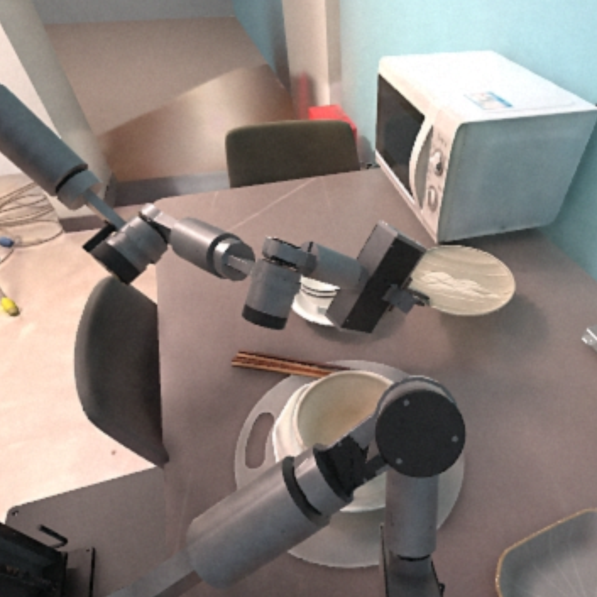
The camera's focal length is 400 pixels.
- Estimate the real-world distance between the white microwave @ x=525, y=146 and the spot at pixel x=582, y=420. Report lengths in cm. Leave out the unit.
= 54.7
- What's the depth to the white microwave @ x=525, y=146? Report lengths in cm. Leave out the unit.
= 79.4
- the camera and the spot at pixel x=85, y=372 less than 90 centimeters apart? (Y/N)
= Y
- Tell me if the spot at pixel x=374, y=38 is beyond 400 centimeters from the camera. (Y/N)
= N
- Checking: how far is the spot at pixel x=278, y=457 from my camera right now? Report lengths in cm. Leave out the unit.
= 51.3
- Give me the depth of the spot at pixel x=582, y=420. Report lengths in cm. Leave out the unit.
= 53.8
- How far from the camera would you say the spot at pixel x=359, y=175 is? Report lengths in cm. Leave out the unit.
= 124.4
